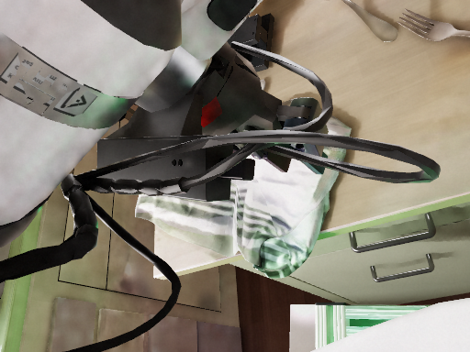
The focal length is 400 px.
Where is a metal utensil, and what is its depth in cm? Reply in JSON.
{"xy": [442, 28], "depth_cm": 48.8}
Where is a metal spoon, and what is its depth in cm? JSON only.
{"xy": [383, 27], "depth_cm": 53.6}
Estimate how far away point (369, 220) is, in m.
0.455
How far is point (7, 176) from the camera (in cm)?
16.4
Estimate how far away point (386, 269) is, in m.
0.783
